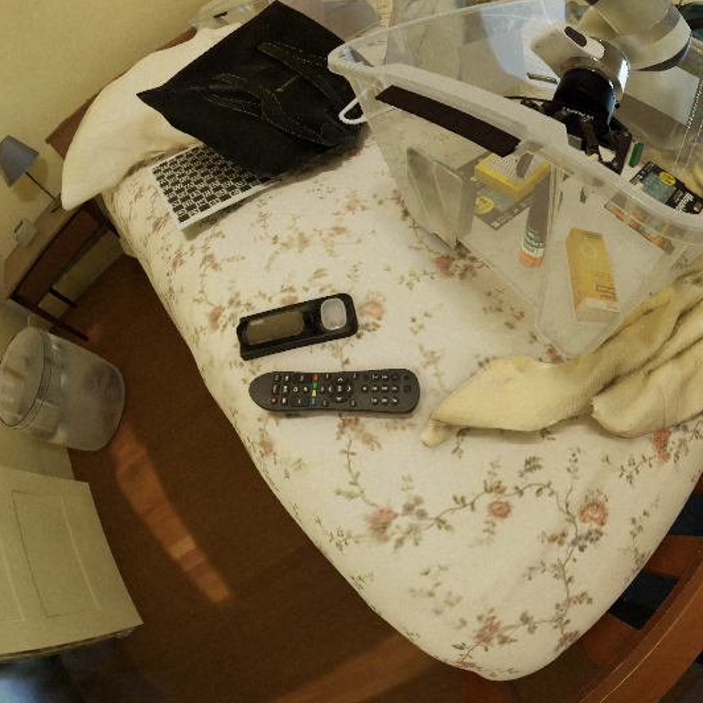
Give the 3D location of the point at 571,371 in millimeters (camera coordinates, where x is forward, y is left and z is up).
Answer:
(309, -216, -22)

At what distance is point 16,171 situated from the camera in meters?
0.94

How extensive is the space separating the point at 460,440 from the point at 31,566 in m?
1.46

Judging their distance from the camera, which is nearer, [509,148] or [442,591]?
[509,148]

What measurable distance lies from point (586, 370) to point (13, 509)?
165.8 cm

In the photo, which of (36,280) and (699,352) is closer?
(699,352)

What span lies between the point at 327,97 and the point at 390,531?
2.303ft

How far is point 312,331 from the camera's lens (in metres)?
0.43

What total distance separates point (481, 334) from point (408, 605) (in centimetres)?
31.7

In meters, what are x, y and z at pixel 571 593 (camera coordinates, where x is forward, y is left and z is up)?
(0.266, -0.227, -0.253)

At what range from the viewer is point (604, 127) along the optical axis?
274mm

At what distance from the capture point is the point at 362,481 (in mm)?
366

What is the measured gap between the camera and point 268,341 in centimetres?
43.2

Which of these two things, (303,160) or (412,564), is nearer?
(412,564)

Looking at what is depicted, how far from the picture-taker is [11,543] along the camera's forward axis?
2.363 ft

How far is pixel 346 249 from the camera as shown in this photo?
0.49 m

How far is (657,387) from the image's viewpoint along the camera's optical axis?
0.953ft

